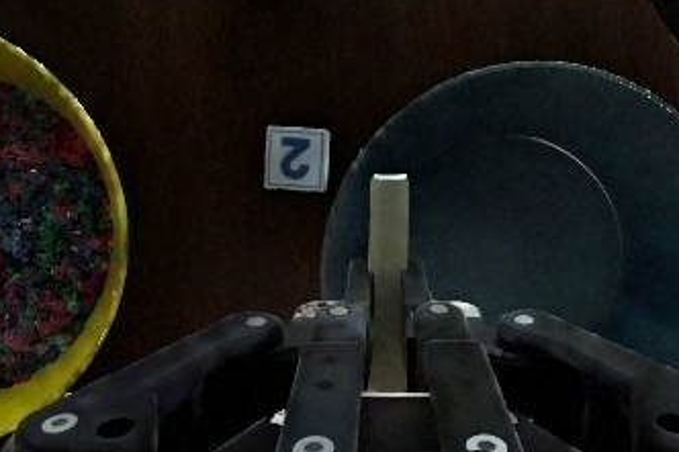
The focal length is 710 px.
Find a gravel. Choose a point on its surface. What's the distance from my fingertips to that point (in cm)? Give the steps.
Where the fingertips would meet: at (386, 290), depth ≈ 20.9 cm
Gravel: at (43, 154), depth ≈ 31.1 cm
Ahead = object depth - fingertip depth = 31.1 - 20.9 = 10.2 cm
Right of the fingertips ≈ -14.7 cm
Down from the fingertips ≈ -4.5 cm
Total distance = √(ahead² + right² + down²) = √(10.2² + (-14.7)² + (-4.5)²) = 18.4 cm
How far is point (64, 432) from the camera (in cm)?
11.7
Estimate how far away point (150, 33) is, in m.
0.341
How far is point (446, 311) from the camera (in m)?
0.162
